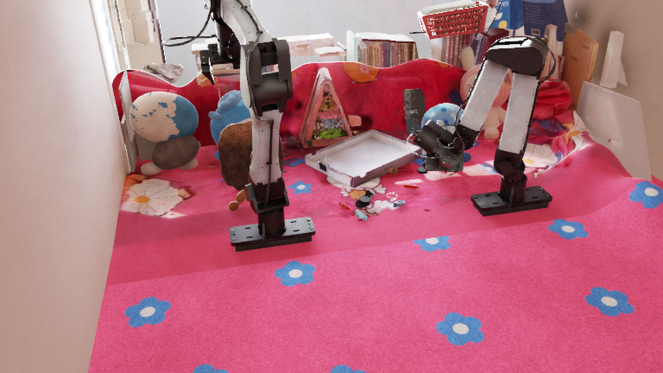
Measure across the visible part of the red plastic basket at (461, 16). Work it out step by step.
Actual span ≈ 21.5 cm
Edge pixels: (421, 26), (486, 15)
Span in the image = √((486 - 421)² + (26 - 15)²) = 66 px
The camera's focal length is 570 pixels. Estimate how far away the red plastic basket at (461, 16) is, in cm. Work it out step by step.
Distance = focal length × actual span / span in the image = 570 × 21.5 / 66 = 185.7 cm
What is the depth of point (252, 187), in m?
1.286
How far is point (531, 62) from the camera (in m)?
1.249
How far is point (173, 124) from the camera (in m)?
1.614
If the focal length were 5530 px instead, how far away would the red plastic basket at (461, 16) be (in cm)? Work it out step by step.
Distance = focal length × actual span / span in the image = 5530 × 21.5 / 66 = 1801.4 cm
